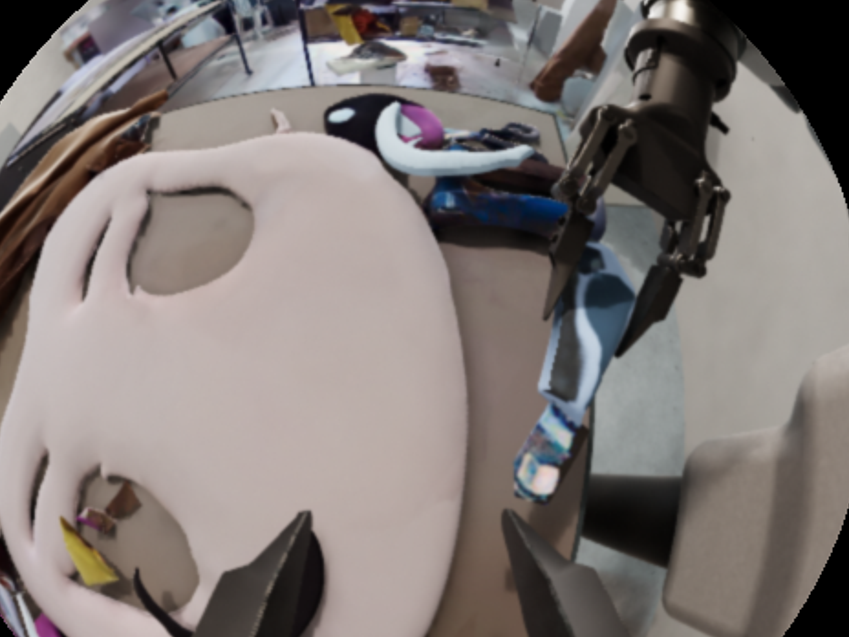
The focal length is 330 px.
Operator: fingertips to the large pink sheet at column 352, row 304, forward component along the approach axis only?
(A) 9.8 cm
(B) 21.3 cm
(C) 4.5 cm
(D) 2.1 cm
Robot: B
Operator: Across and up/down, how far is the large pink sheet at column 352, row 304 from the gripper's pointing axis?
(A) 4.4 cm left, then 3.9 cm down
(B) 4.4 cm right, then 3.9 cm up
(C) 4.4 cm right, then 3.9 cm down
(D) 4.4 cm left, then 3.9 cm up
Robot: D
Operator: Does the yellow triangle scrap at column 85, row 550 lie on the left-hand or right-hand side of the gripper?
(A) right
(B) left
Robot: B
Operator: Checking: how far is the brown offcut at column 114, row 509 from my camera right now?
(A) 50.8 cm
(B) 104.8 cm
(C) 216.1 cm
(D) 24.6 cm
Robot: D
